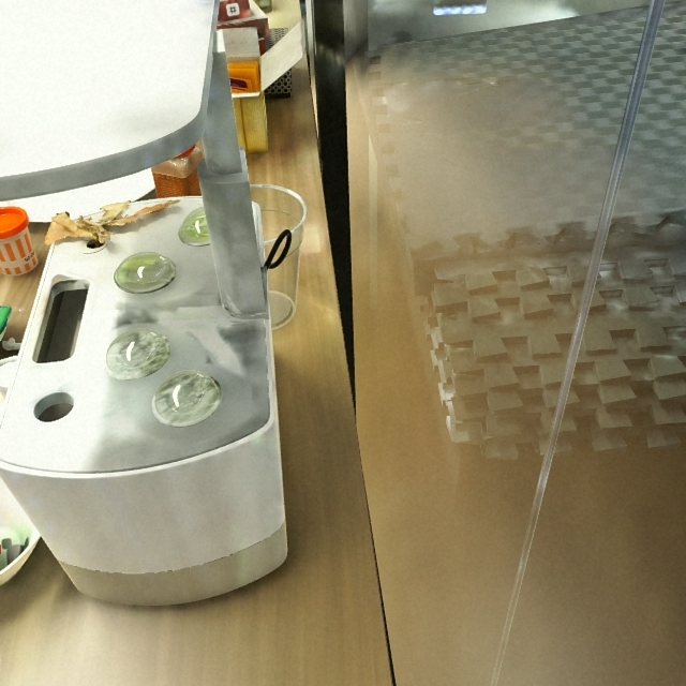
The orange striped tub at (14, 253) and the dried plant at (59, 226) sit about 222 millimetres from each other.
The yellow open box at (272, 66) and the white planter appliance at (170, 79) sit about 624 millimetres from each other.
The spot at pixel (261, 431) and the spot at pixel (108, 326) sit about 137 millimetres from each other.
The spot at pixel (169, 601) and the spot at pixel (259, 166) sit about 574 millimetres from each other.
